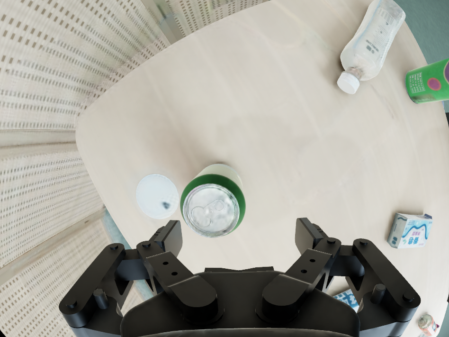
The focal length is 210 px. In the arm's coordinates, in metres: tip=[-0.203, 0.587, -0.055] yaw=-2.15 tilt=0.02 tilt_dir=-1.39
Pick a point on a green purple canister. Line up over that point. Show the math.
Green purple canister: at (443, 84)
Where the gripper would land: (237, 213)
Offset right in the image: about 0.321 m
Offset up in the image: about 0.165 m
Image right, in the arm's axes = (cos(yaw), sin(yaw)) = (cos(-2.15), sin(-2.15)) = (-0.547, -0.837)
Image up, in the arm's axes = (-sin(yaw), cos(yaw)) = (0.837, -0.547)
Move = offset right * image right + offset up * image up = 0.321 * (-0.547, -0.837) + 0.165 * (0.837, -0.547) = (-0.037, -0.359) m
Goal = tip + move = (-0.203, 0.587) + (-0.037, -0.359) = (-0.240, 0.228) m
Length of the move = sqrt((-0.037)^2 + (-0.359)^2) = 0.361 m
Lined up to begin with (within 0.02 m)? 0.361 >= 0.02, so no
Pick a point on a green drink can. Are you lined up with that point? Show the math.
Green drink can: at (218, 214)
Where the gripper would land: (237, 213)
Offset right in the image: about -0.018 m
Offset up in the image: about -0.001 m
Image right, in the arm's axes = (cos(yaw), sin(yaw)) = (cos(-2.15), sin(-2.15)) = (-0.547, -0.837)
Image up, in the arm's axes = (-sin(yaw), cos(yaw)) = (0.837, -0.547)
Move = offset right * image right + offset up * image up = -0.018 * (-0.547, -0.837) + (-0.001) * (0.837, -0.547) = (0.009, 0.016) m
Goal = tip + move = (-0.203, 0.587) + (0.009, 0.016) = (-0.194, 0.603) m
Length of the move = sqrt(0.009^2 + 0.016^2) = 0.018 m
Lined up (within 0.02 m)? 0.018 < 0.02, so yes
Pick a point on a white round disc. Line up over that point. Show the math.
White round disc: at (158, 204)
Where the gripper would land: (237, 213)
Offset right in the image: about -0.119 m
Offset up in the image: about -0.025 m, ignoring height (the point only appears above the landing spot because of the viewpoint)
Image right, in the arm's axes = (cos(yaw), sin(yaw)) = (cos(-2.15), sin(-2.15)) = (-0.547, -0.837)
Image up, in the arm's axes = (-sin(yaw), cos(yaw)) = (0.837, -0.547)
Move = offset right * image right + offset up * image up = -0.119 * (-0.547, -0.837) + (-0.025) * (0.837, -0.547) = (0.044, 0.113) m
Goal = tip + move = (-0.203, 0.587) + (0.044, 0.113) = (-0.159, 0.700) m
Length of the move = sqrt(0.044^2 + 0.113^2) = 0.121 m
Lined up to begin with (within 0.02 m)? 0.121 >= 0.02, so no
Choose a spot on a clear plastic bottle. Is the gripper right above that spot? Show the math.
Clear plastic bottle: at (380, 19)
Where the gripper would land: (237, 213)
Offset right in the image: about 0.226 m
Offset up in the image: about 0.264 m
Image right, in the arm's axes = (cos(yaw), sin(yaw)) = (cos(-2.15), sin(-2.15)) = (-0.547, -0.837)
Image up, in the arm's axes = (-sin(yaw), cos(yaw)) = (0.837, -0.547)
Move = offset right * image right + offset up * image up = 0.226 * (-0.547, -0.837) + 0.264 * (0.837, -0.547) = (0.097, -0.334) m
Goal = tip + move = (-0.203, 0.587) + (0.097, -0.334) = (-0.106, 0.253) m
Length of the move = sqrt(0.097^2 + (-0.334)^2) = 0.348 m
Lined up (within 0.02 m)? 0.348 >= 0.02, so no
